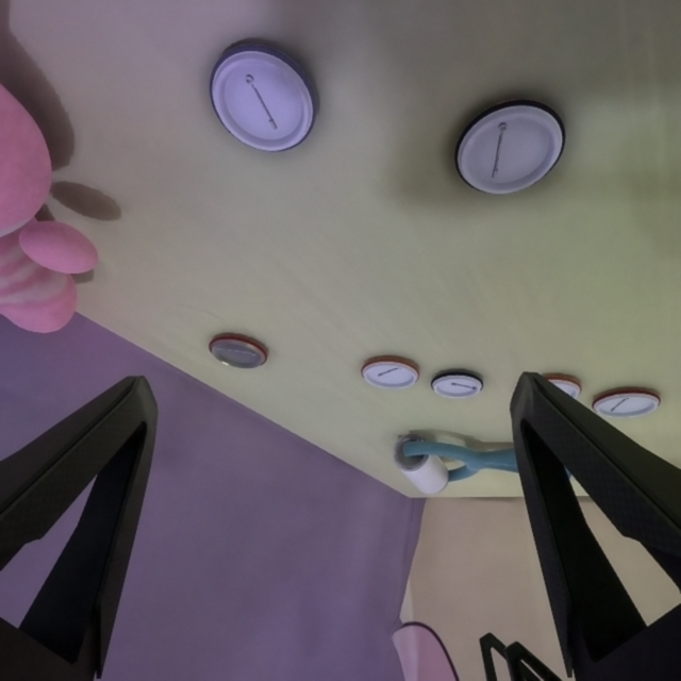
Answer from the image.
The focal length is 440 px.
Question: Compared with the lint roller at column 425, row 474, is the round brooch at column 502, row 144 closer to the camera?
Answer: Yes.

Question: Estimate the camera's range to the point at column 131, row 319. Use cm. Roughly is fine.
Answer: 36

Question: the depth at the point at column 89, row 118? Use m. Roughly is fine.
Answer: 0.20

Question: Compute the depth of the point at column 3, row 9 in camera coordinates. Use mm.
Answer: 167

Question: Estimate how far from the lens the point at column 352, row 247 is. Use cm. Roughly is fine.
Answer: 26

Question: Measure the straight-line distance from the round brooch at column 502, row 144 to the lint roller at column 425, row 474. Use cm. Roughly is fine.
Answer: 40

